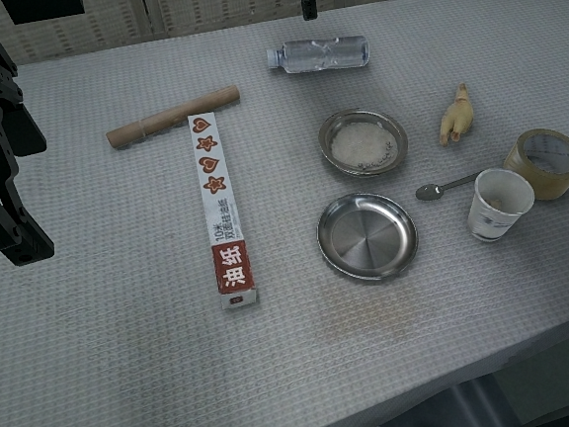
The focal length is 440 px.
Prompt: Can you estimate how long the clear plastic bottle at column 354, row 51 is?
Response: 165 mm

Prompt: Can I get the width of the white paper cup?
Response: 100 mm

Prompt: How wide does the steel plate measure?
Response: 142 mm

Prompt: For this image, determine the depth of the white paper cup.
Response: 608 mm

